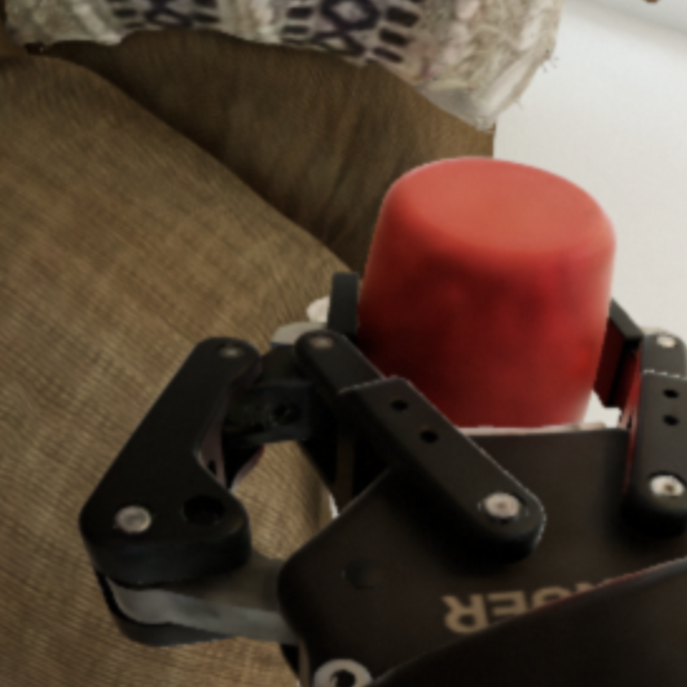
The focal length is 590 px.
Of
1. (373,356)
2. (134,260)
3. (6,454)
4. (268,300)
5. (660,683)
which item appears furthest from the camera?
(268,300)

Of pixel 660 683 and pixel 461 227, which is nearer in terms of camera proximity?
pixel 660 683

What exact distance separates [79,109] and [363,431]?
36.5cm

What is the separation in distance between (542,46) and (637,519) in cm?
34.6

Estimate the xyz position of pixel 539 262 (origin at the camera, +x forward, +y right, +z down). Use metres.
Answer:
(0.107, 0.038, -0.014)

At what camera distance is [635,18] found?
1.132 m

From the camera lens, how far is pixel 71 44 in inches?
15.48

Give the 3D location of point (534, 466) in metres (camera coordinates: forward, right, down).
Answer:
(0.092, 0.030, 0.021)

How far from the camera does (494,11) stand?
293 millimetres

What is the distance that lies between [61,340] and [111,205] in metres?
0.094

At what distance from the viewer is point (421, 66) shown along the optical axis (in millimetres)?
344

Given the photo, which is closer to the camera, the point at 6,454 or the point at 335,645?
the point at 335,645

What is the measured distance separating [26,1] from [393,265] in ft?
1.272

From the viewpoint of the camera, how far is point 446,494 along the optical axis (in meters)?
0.079

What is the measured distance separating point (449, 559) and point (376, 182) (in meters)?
0.423

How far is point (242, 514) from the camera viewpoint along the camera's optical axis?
79mm

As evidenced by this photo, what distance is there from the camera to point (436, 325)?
0.118 metres

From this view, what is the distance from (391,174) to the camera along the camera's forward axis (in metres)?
0.468

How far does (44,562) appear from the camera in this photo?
0.840 ft

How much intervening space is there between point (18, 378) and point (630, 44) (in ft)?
4.384

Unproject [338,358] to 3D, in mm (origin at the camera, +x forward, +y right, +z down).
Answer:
(116, -1, 3)

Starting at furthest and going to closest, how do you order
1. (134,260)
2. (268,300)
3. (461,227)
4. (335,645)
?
(268,300) → (134,260) → (461,227) → (335,645)

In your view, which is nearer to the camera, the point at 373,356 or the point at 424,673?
the point at 424,673
